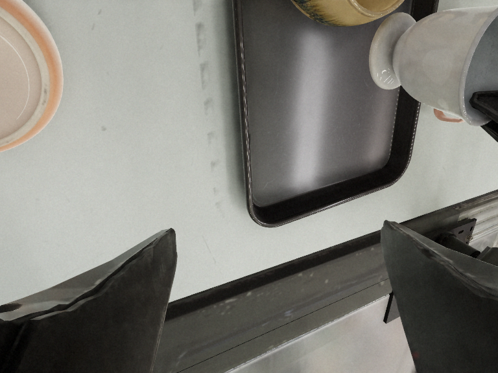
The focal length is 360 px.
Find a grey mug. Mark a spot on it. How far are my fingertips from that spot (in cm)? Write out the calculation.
Where the fingertips would meet: pixel (279, 222), depth ≈ 14.5 cm
Grey mug: pixel (474, 43), depth ≈ 23.1 cm
Forward = object depth − fingertip depth = 23.1 − 14.5 = 8.6 cm
Right of the fingertips ≈ 12.4 cm
Down from the fingertips ≈ -10.8 cm
Distance = √(forward² + right² + down²) = √(8.6² + 12.4² + (-10.8)²) = 18.6 cm
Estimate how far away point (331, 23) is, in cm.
28.5
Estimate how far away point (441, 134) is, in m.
0.53
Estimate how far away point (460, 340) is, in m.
0.09
